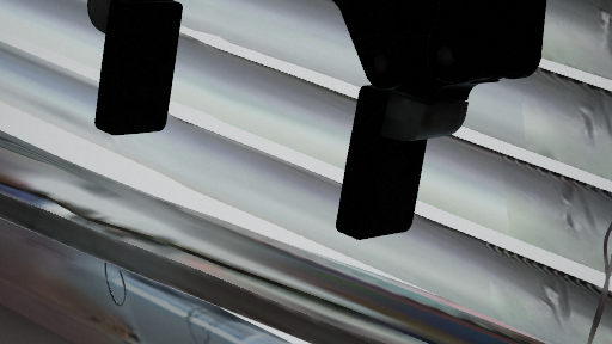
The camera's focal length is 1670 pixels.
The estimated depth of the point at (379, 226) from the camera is 406 mm.
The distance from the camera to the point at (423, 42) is 385 mm.
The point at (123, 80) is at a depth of 457 mm.
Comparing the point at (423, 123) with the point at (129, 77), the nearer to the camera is the point at (423, 123).
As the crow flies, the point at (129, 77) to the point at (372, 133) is 92 mm.
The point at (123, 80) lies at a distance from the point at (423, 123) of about 105 mm.
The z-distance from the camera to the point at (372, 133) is 394 mm.
